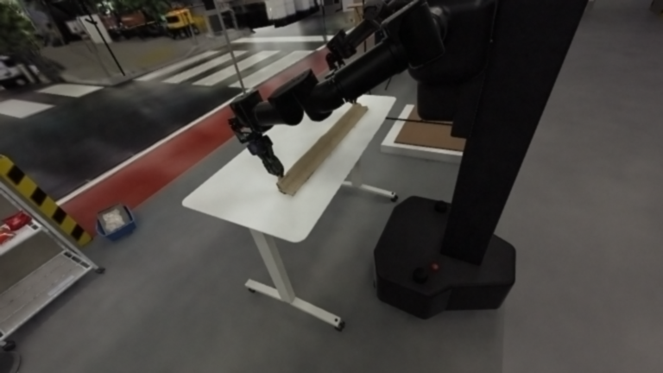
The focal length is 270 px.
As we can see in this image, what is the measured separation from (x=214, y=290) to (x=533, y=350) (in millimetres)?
1707

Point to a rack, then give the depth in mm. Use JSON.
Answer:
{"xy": [50, 228], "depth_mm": 1656}

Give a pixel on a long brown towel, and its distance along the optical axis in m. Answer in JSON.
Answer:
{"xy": [357, 112], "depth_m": 1.523}

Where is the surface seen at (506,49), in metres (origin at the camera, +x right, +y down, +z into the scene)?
(0.461, -0.361, 0.720)

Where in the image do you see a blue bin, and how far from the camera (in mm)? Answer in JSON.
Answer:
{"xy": [132, 224], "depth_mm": 2180}

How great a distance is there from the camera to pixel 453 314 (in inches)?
55.32

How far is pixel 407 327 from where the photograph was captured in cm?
138.5

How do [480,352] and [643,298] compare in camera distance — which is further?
[643,298]

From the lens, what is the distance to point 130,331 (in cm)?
155.6

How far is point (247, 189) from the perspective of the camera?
113.0cm

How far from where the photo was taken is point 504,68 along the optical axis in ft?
2.45

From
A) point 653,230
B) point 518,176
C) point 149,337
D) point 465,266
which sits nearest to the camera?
point 465,266

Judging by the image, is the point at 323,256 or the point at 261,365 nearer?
the point at 261,365

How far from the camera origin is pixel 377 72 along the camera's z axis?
656mm

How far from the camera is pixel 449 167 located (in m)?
2.31

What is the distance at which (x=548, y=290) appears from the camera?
4.719 feet

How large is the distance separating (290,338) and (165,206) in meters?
1.69

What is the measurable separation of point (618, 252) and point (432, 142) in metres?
1.38

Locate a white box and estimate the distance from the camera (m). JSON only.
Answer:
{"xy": [393, 134], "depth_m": 2.682}

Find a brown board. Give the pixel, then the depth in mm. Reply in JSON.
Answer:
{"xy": [431, 132], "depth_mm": 2584}

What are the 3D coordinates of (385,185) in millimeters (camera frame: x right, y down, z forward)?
(444, -11, 2247)

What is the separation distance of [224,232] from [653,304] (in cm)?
249.4
